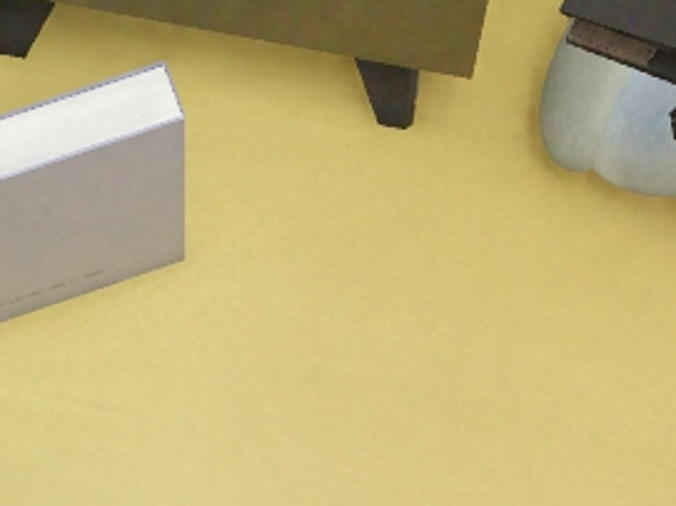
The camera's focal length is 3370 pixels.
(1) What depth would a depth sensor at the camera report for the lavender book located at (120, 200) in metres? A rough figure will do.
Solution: ~1.8 metres
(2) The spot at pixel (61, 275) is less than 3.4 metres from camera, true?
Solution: yep
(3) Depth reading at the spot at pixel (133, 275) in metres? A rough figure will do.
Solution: ~2.0 metres
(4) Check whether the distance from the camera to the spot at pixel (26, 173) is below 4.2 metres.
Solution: yep
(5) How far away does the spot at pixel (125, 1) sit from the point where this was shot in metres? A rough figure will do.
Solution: ~1.9 metres
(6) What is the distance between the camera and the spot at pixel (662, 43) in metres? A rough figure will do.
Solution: ~1.7 metres
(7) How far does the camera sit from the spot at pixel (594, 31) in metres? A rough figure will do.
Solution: ~1.8 metres
